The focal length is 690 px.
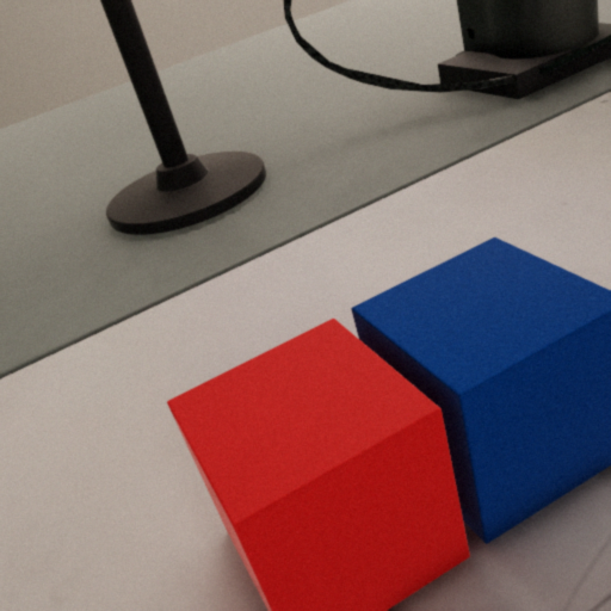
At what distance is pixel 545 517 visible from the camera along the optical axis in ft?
0.568

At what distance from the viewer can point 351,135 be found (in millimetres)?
482

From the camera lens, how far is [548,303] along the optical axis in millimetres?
165

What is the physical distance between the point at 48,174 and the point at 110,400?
39.2 centimetres

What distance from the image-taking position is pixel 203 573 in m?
0.186

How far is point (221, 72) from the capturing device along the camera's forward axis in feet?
2.545

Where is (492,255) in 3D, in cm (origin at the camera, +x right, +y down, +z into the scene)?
(5.1, -1.4, 18.9)

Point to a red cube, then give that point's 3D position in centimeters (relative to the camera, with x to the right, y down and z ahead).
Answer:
(355,531), at (1.1, 4.8, 14.7)

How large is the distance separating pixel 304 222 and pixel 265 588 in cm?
25.9

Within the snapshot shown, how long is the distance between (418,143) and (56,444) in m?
0.290

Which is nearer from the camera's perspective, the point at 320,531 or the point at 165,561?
the point at 320,531

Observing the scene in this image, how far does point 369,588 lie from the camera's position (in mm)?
157

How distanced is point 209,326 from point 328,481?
0.542ft

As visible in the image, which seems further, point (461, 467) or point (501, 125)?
point (501, 125)

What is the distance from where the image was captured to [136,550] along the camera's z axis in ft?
0.651

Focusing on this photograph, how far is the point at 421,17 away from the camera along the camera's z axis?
750 millimetres

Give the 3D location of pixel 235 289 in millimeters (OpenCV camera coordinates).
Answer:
(-32, -7, 316)

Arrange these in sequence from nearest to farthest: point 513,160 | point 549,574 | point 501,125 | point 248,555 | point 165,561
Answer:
1. point 248,555
2. point 549,574
3. point 165,561
4. point 513,160
5. point 501,125
